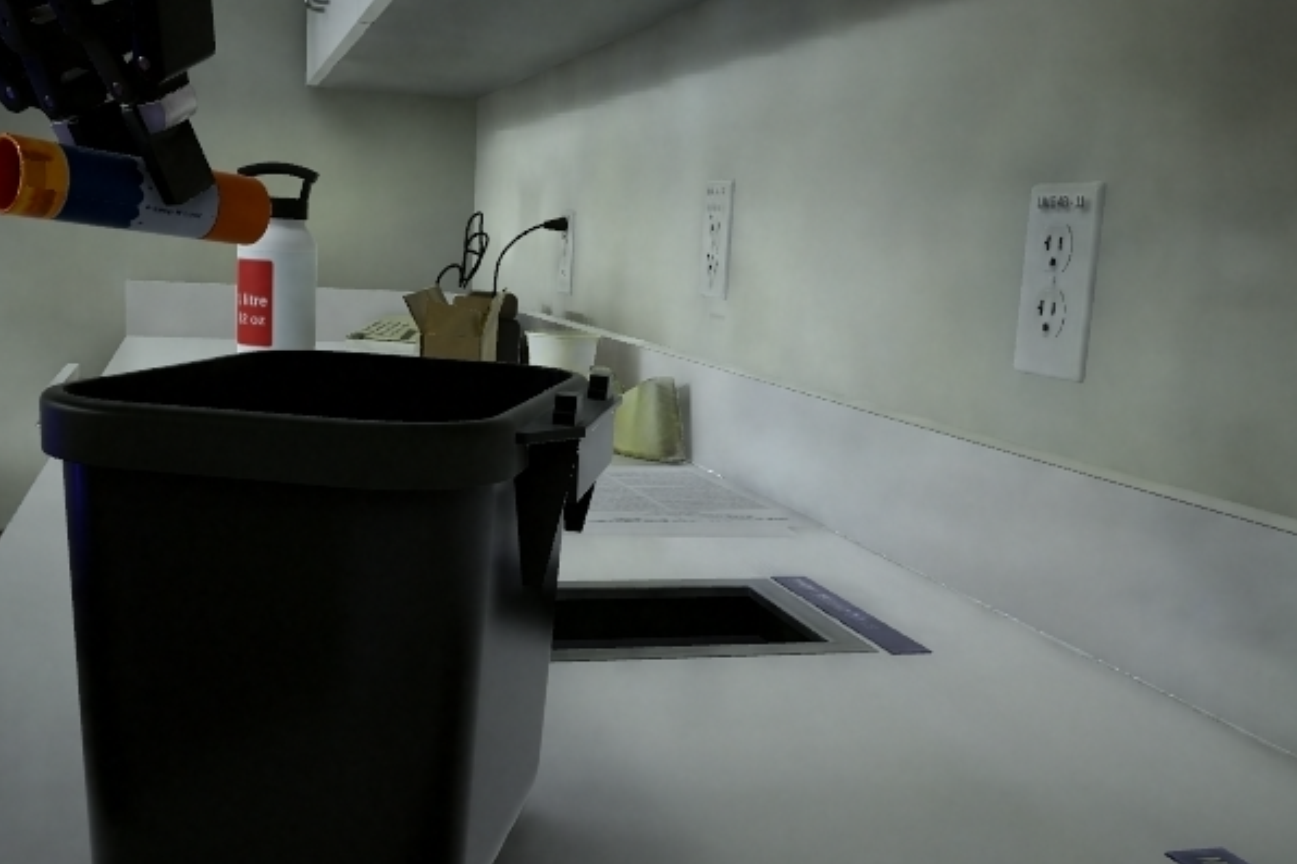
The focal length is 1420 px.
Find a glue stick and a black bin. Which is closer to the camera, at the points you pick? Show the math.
Glue stick: pixel (105, 188), depth ≈ 49.4 cm
Black bin: pixel (355, 551), depth ≈ 35.4 cm
Comparison: 35.4 < 49.4
Answer: black bin
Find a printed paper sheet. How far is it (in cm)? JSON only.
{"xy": [682, 492], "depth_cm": 121.8}
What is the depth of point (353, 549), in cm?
35.4
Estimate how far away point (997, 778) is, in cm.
59.4
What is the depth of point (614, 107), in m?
1.780
